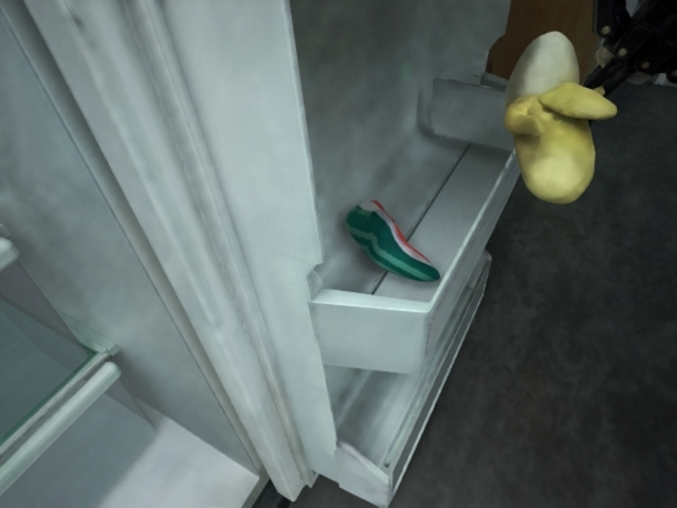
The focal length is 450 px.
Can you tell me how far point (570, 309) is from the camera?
3.573 ft

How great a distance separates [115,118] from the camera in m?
0.237

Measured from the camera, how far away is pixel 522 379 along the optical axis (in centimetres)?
97.0

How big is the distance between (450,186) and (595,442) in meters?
0.643

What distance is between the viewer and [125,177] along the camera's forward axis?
27.4 centimetres

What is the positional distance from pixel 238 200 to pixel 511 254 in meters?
1.071

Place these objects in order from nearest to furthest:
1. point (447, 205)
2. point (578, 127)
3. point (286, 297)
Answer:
1. point (578, 127)
2. point (286, 297)
3. point (447, 205)

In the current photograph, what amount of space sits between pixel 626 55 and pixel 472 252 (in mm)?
199

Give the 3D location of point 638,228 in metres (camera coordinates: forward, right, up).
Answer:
(1.268, 0.848, 0.073)

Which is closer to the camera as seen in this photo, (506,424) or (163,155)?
(163,155)

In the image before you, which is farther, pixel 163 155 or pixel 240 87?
pixel 163 155

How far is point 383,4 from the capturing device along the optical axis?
0.450 m

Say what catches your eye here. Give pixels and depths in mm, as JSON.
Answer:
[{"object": "yellow banana toy", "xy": [534, 90], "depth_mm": 327}]

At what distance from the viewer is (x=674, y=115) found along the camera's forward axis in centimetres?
166.1

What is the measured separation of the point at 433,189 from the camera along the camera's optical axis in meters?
0.576

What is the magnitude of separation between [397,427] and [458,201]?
1.193 ft

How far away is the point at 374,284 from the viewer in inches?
18.69

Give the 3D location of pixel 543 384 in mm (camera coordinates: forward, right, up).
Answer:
(959, 438, -280)
